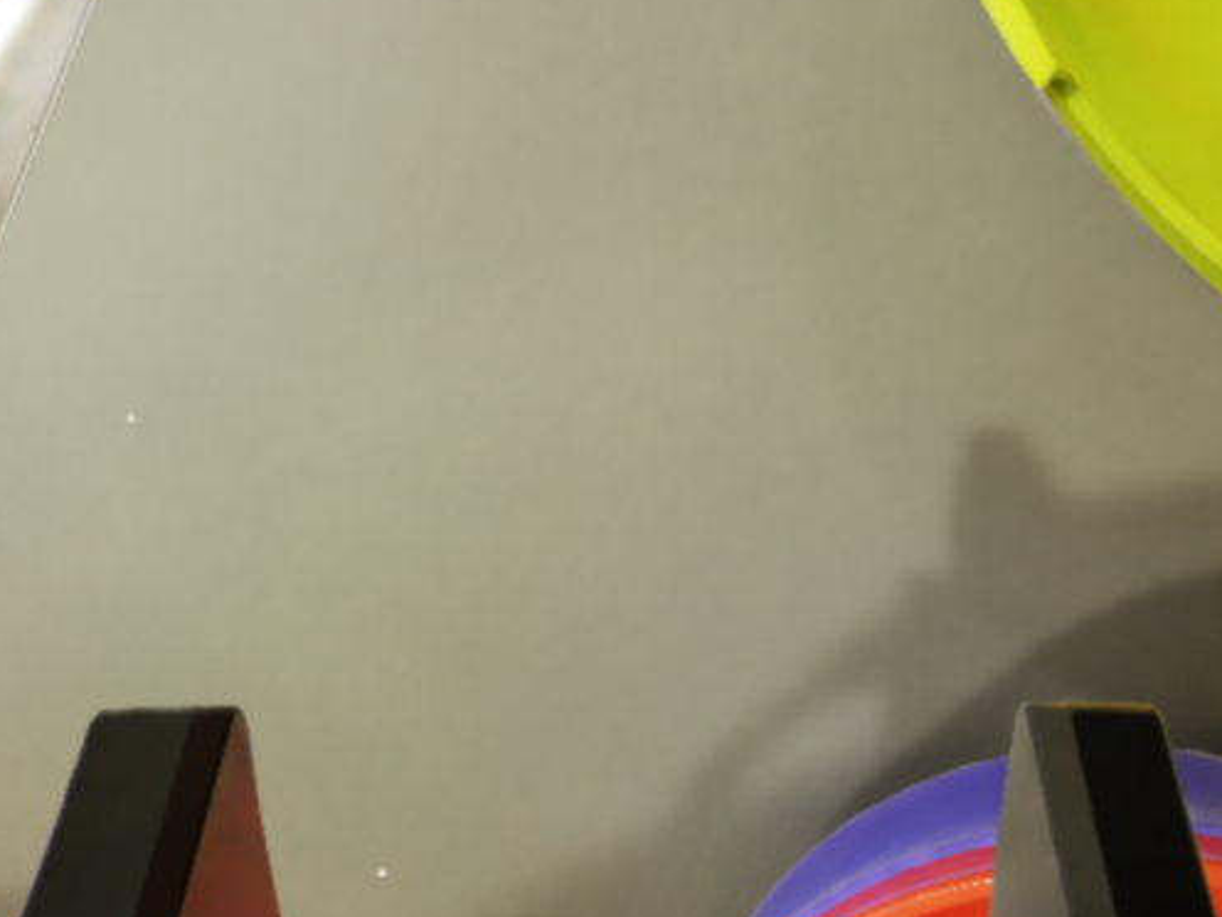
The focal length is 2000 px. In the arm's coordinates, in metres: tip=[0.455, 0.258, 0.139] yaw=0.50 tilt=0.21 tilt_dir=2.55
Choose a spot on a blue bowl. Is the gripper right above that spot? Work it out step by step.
Blue bowl: at (868, 846)
Going straight down, the gripper lands at: (805, 52)
Error right in the image ≈ 0.013 m
Error up in the image ≈ -0.106 m
Image right, in the arm's axes = (cos(yaw), sin(yaw)) = (cos(0.50), sin(0.50)) = (0.878, 0.479)
Image up, in the arm's axes = (-sin(yaw), cos(yaw)) = (-0.479, 0.878)
Move = error right · image right + error up · image up = 0.013 · (0.878, 0.479) + (-0.106) · (-0.479, 0.878) = (0.062, -0.087) m
Goal = tip + move = (0.455, 0.258) + (0.062, -0.087) = (0.517, 0.171) m
Length of the move = √(0.062² + (-0.087)²) = 0.107 m
Lined up (within 0.02 m)? 0.107 ≥ 0.02, so no
